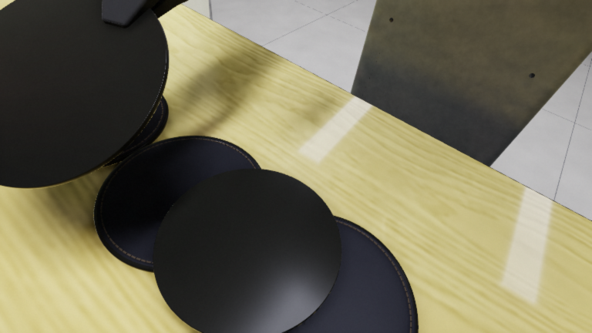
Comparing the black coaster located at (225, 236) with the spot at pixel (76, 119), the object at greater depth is the black coaster located at (225, 236).
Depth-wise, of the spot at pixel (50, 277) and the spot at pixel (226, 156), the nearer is the spot at pixel (50, 277).
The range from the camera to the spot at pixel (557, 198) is 126.0 cm.
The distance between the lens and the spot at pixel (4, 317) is 16.0 cm.
